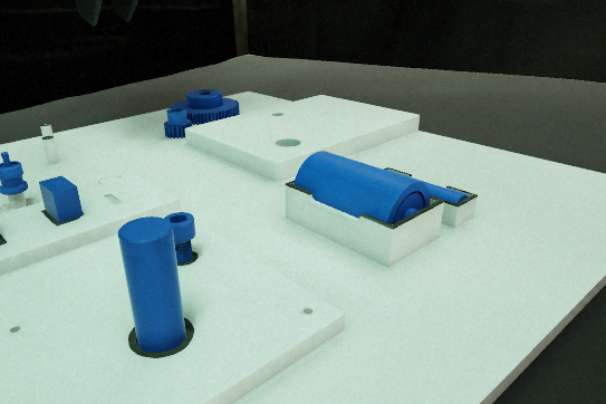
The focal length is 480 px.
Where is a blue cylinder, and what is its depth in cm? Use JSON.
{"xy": [144, 267], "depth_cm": 14.1}
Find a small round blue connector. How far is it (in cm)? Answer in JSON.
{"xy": [15, 184], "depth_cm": 26.7}
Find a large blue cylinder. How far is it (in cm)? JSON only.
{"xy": [359, 181], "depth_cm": 21.8}
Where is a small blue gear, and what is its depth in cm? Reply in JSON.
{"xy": [174, 118], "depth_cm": 38.3}
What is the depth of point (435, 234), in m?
0.225
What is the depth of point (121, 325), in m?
0.168
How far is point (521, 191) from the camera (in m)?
0.273
